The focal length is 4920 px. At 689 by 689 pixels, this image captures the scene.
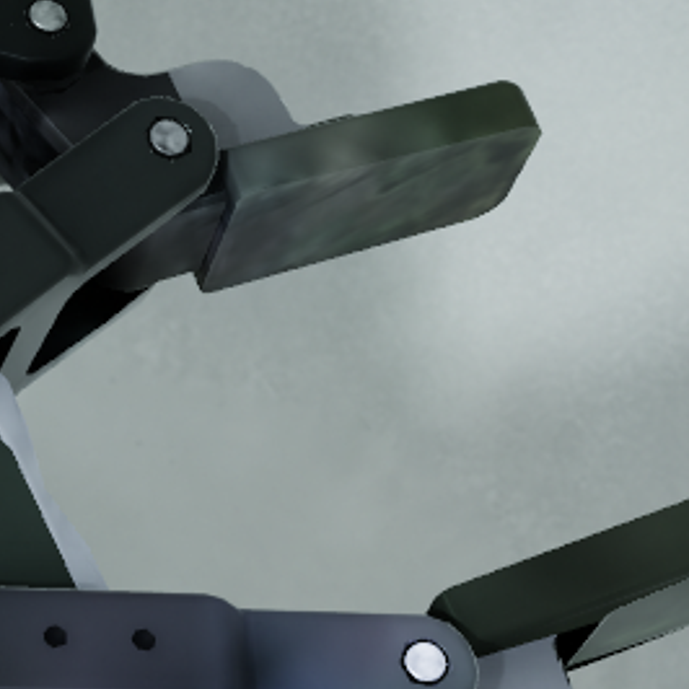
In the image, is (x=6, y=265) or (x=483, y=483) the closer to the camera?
(x=6, y=265)

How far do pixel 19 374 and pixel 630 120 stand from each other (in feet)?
2.40

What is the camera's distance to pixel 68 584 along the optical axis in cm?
50.4

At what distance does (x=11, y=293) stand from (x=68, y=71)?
33mm

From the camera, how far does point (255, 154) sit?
0.53 metres

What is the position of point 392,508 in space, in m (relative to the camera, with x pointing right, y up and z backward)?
(0.012, -0.041, -1.220)

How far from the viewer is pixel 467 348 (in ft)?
4.05

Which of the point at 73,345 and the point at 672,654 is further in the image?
the point at 672,654

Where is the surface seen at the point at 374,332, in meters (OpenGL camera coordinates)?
(0.007, 0.003, -1.237)

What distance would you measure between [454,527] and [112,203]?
0.70 meters

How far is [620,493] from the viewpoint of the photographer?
1.22 m

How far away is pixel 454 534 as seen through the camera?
121.6cm

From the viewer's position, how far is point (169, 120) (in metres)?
0.53

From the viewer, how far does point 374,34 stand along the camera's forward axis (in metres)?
1.27

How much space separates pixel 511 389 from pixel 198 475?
0.08 m

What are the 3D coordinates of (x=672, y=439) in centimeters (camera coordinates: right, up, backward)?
(8.1, -2.3, -122.1)

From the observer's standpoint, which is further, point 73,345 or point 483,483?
point 483,483

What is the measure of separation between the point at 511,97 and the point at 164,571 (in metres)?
0.68

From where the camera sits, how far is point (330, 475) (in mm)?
1224

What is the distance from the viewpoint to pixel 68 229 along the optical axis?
520 mm

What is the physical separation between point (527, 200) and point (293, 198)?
71.3 centimetres
